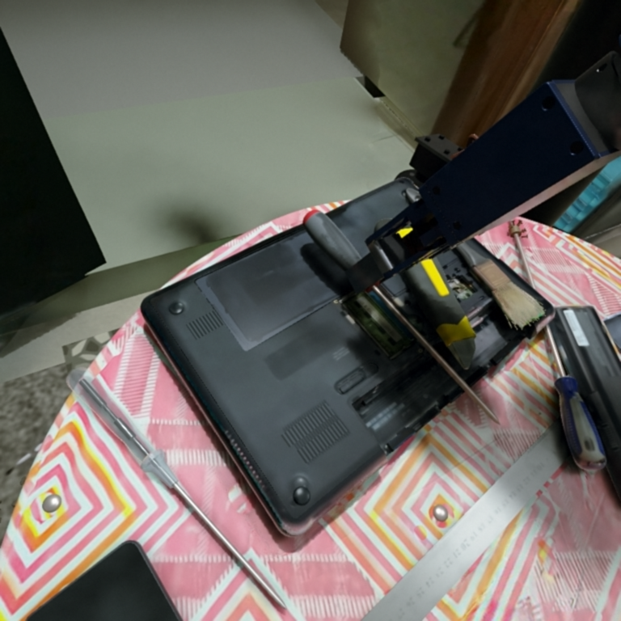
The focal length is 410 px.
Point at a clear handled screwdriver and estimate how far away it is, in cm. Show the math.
Position in the image: (110, 415)
Edge pixels: (71, 372), (283, 602)
Span in the image = √((283 − 71)² + (602 − 372)²) = 313 px
Physical span ≈ 22.6 cm
Depth = focal length × physical span / span in the image = 410 × 22.6 / 313 = 29.6 cm
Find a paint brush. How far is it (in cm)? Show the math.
Position in the image: (489, 273)
Edge pixels: (461, 257), (533, 320)
Span in the image = √((533 − 461)² + (320 − 257)²) = 96 px
Physical span ≈ 9.0 cm
Depth = focal length × physical span / span in the image = 410 × 9.0 / 96 = 38.4 cm
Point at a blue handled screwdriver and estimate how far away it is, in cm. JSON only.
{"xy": [585, 435], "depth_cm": 34.2}
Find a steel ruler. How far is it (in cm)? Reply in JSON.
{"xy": [500, 511], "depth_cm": 32.3}
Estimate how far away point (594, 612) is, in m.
0.296
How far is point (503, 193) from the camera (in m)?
0.204
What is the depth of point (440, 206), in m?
0.232
